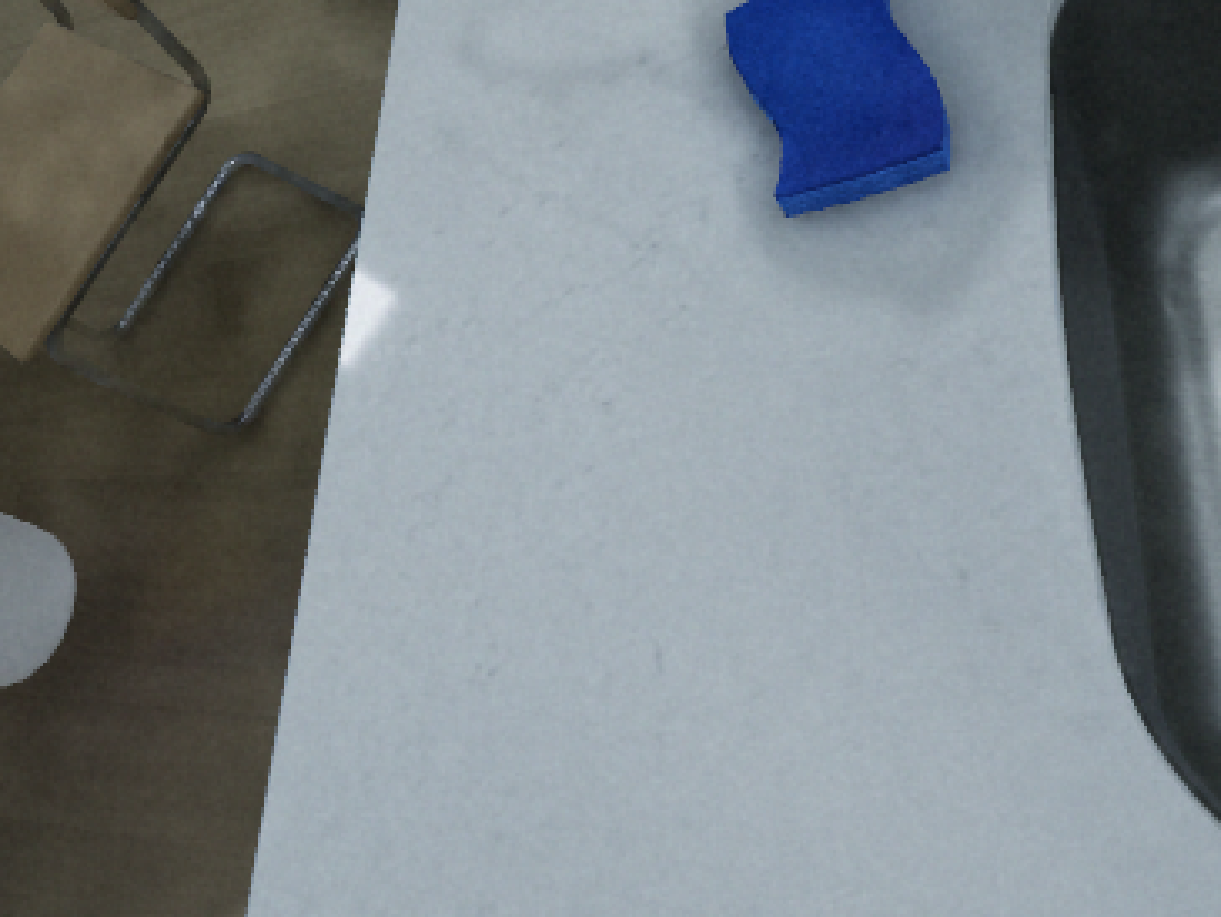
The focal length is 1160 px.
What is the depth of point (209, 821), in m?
1.644
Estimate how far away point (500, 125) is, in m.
0.628
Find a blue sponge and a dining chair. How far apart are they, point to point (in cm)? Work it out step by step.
Blue sponge: at (841, 102), depth ≈ 50.0 cm
Dining chair: at (11, 252), depth ≈ 164.8 cm
Gap in the image plane ≈ 81.4 cm
Depth gap = 164.8 − 50.0 = 114.8 cm
Total distance = √(gap in the image plane² + depth gap²) = √(81.4² + 114.8²) = 140.7 cm
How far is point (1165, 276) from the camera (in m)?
0.650
